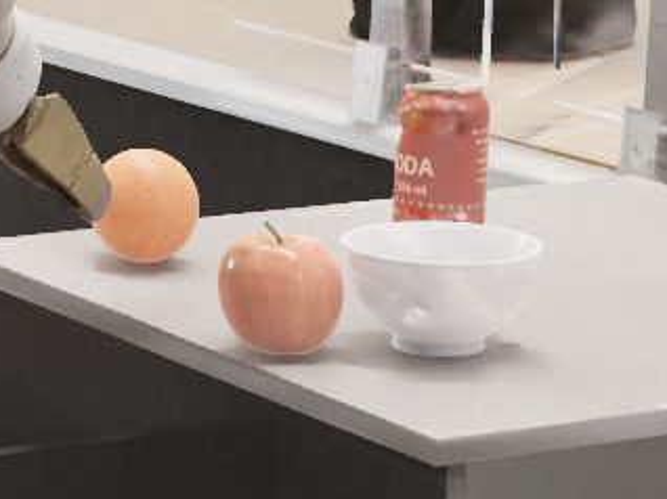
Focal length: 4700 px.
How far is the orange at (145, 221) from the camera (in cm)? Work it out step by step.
Real size ≈ 7.7 cm
Edges: (138, 261), (158, 151)
Size in the image = sqrt((158 - 138)^2 + (261 - 151)^2) = 112 px
Depth = focal length * real size / size in the image = 4700 * 7.7 / 112 = 323.1 cm
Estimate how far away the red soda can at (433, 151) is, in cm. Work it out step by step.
Real size ≈ 6.4 cm
Edges: (396, 150), (488, 154)
Size in the image = sqrt((488 - 396)^2 + (154 - 150)^2) = 92 px
Depth = focal length * real size / size in the image = 4700 * 6.4 / 92 = 327.0 cm
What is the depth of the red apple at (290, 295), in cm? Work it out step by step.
Real size ≈ 8.3 cm
Edges: (218, 270), (341, 313)
Size in the image = sqrt((341 - 218)^2 + (313 - 270)^2) = 130 px
Depth = focal length * real size / size in the image = 4700 * 8.3 / 130 = 300.1 cm
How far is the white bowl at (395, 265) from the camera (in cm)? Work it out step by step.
Real size ≈ 11.0 cm
Edges: (354, 289), (528, 289)
Size in the image = 528 - 354 = 174 px
Depth = focal length * real size / size in the image = 4700 * 11.0 / 174 = 297.1 cm
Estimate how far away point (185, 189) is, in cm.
321.4
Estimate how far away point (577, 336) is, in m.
3.08
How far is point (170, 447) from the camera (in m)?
3.36
